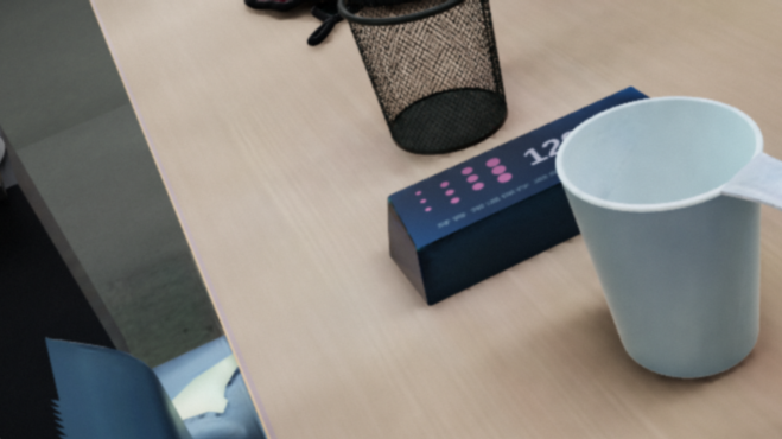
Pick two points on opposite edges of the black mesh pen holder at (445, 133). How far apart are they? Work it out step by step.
True size ≈ 8.7 cm
Edges: (370, 81), (498, 58)
Apparent size = sqrt((498 - 370)^2 + (81 - 58)^2) = 130 px
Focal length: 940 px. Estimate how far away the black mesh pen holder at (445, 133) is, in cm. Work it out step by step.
Depth = focal length * true size / apparent size = 940 * 8.7 / 130 = 62.9 cm
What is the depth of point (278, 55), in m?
0.788
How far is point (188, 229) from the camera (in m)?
0.606
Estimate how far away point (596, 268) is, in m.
0.396
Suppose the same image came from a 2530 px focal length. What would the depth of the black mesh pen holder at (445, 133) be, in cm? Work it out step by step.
Depth = focal length * true size / apparent size = 2530 * 8.7 / 130 = 169.3 cm
